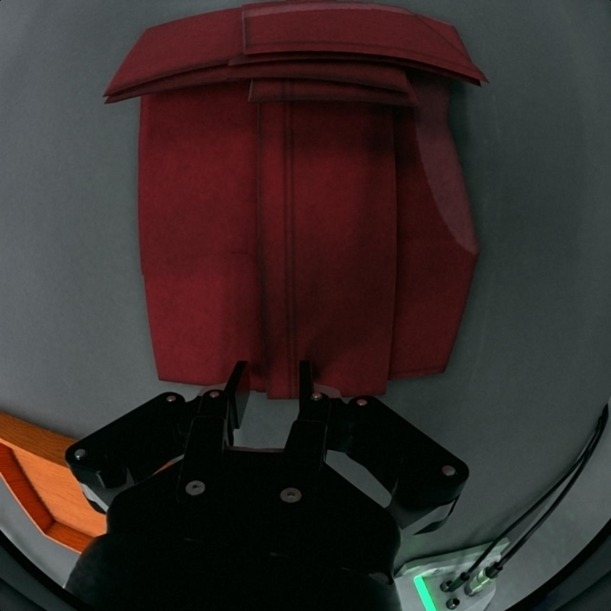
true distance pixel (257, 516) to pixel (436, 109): 22 centimeters
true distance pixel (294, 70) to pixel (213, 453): 15 centimeters
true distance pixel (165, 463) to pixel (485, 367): 22 centimeters
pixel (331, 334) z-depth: 17 centimeters
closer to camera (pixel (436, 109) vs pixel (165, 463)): pixel (165, 463)
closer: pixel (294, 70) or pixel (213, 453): pixel (213, 453)
